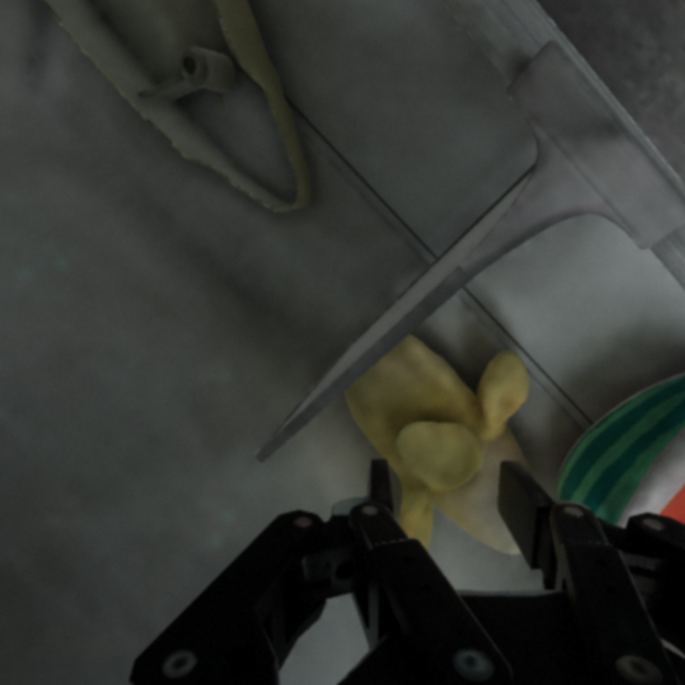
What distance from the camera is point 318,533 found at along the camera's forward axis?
10.9 centimetres

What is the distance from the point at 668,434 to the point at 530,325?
6.8 cm

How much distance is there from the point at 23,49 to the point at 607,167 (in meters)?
0.272

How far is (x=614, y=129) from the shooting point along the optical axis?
3.05 inches

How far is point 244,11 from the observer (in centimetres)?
17.6

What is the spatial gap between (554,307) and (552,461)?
0.085m

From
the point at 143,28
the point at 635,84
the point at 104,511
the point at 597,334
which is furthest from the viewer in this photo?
the point at 635,84

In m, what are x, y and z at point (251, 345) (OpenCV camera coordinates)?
(-0.047, 0.004, 0.233)

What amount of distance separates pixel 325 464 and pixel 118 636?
109 mm

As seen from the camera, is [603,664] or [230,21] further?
[230,21]

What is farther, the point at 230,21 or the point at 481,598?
the point at 230,21

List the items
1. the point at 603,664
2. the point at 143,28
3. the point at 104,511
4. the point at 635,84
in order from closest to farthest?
the point at 603,664 < the point at 104,511 < the point at 143,28 < the point at 635,84

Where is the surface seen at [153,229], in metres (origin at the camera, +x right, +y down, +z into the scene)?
(-0.097, -0.056, 0.239)

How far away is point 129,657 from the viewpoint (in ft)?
0.447

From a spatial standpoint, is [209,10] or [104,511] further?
[209,10]

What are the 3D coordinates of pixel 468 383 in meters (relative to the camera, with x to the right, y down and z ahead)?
(0.064, 0.023, 0.217)

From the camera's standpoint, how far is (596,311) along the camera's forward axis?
0.583 feet

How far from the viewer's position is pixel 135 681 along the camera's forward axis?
0.218 feet

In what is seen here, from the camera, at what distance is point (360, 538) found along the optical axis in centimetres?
10.5

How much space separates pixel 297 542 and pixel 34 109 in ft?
0.834

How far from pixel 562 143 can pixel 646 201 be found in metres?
0.018

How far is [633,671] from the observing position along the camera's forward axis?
0.060 m

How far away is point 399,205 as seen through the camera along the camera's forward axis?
194 mm
